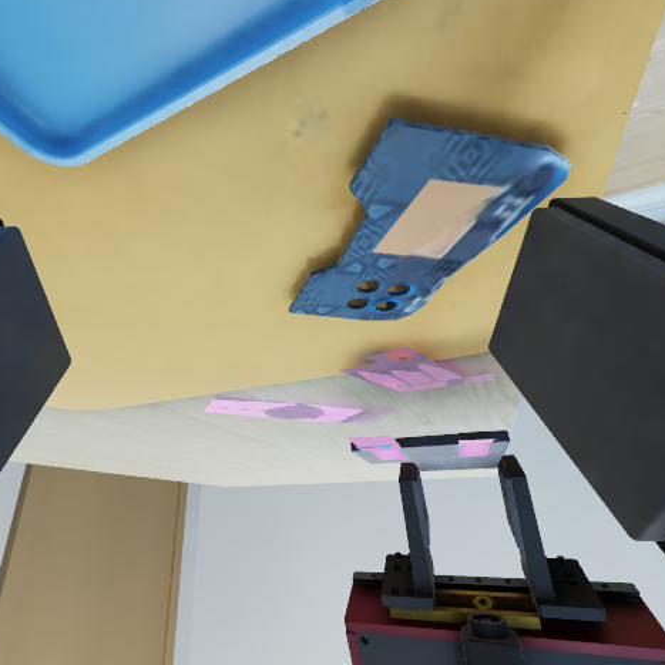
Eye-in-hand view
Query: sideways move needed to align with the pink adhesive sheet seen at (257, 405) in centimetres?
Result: 1.1 cm to the left.
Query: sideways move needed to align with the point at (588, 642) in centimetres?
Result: 14.6 cm to the right.
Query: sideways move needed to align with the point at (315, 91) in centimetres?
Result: 0.7 cm to the right.
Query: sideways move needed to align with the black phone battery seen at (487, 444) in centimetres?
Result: 8.9 cm to the right.
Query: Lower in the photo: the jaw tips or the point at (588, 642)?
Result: In the photo, the point at (588, 642) appears lower than the jaw tips.
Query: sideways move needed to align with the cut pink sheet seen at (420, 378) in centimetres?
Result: 8.0 cm to the right.
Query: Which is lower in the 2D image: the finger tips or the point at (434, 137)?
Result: The finger tips are lower in the 2D image.
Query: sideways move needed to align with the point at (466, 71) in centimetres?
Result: 3.3 cm to the right.
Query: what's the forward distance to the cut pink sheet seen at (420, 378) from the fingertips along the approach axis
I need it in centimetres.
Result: Estimated 10.4 cm.
